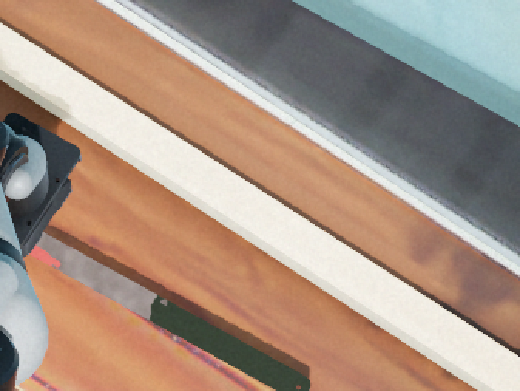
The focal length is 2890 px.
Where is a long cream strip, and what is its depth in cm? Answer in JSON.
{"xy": [159, 149], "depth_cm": 230.1}
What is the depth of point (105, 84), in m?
2.351
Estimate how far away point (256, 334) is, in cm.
226.2
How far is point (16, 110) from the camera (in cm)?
234.8
